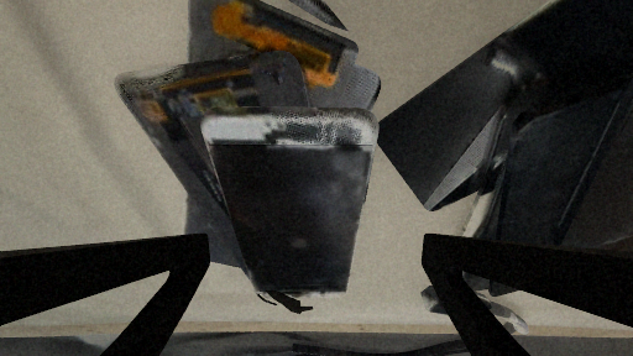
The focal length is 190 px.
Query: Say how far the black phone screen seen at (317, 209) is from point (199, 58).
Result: approximately 8.5 centimeters
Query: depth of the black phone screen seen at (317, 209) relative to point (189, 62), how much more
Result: approximately 3.2 centimeters
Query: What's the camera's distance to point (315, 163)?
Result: approximately 9.1 centimeters
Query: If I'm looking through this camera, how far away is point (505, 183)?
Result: approximately 10.1 centimeters
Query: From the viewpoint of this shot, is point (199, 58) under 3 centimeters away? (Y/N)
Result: N
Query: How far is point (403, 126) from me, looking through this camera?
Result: approximately 9.3 centimeters
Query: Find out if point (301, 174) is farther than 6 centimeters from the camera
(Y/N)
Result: Y
